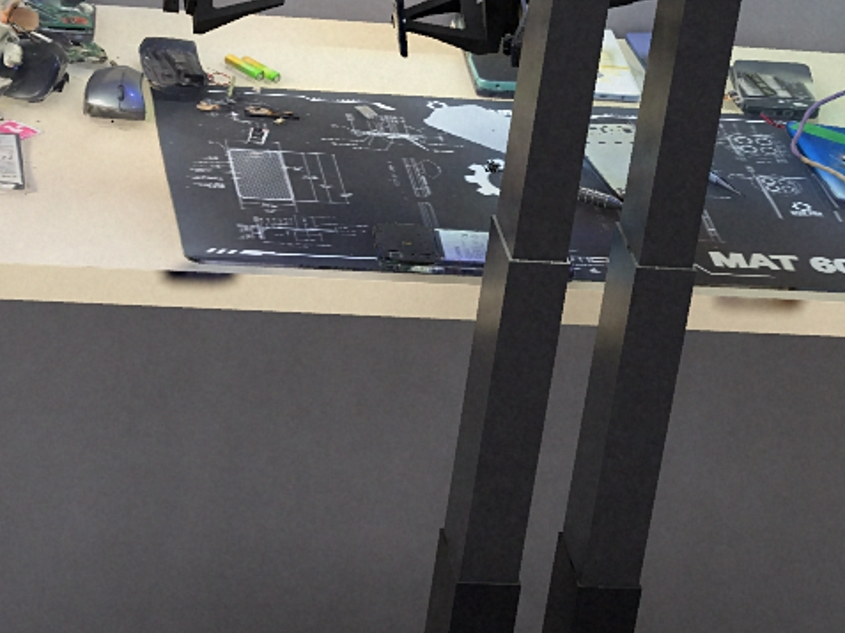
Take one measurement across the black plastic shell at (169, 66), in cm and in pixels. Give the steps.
Physical size ≈ 5.3 cm
Opposite edges: (141, 66), (201, 66)
Size in pixels = 201 - 141 = 60 px
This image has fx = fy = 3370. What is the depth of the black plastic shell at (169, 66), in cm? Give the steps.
Distance = focal length * physical size / size in pixels = 3370 * 5.3 / 60 = 297.7 cm
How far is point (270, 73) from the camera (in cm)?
297.5
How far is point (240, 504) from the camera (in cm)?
334.6
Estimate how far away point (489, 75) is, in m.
3.01
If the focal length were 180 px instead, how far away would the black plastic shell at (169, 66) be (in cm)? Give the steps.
Distance = focal length * physical size / size in pixels = 180 * 5.3 / 60 = 15.9 cm
